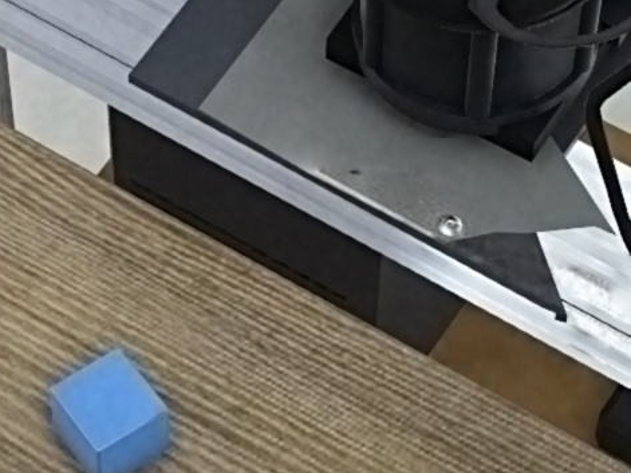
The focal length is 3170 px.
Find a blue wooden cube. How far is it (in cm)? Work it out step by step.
Position in the image: (105, 434)
Opposite edges: (81, 368), (139, 466)
Size in pixels = sqrt((139 - 81)**2 + (466 - 368)**2) = 114 px
True size ~ 4.0 cm
Distance = focal length * true size / size in pixels = 3170 * 4.0 / 114 = 111.2 cm
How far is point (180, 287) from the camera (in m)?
1.129
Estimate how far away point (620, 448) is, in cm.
168.2
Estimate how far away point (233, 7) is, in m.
1.177
